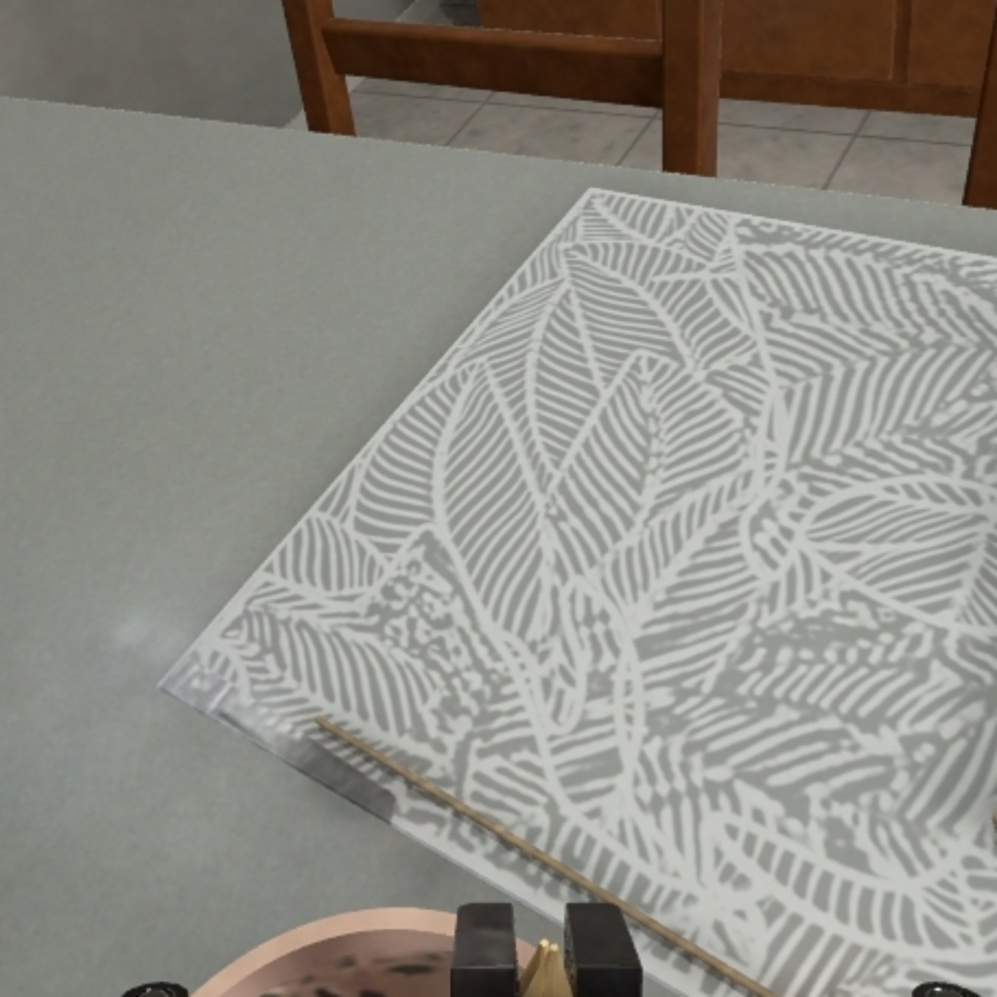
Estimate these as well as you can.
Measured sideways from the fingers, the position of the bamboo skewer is 0.7 inches left.
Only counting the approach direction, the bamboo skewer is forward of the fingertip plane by 6.7 inches.
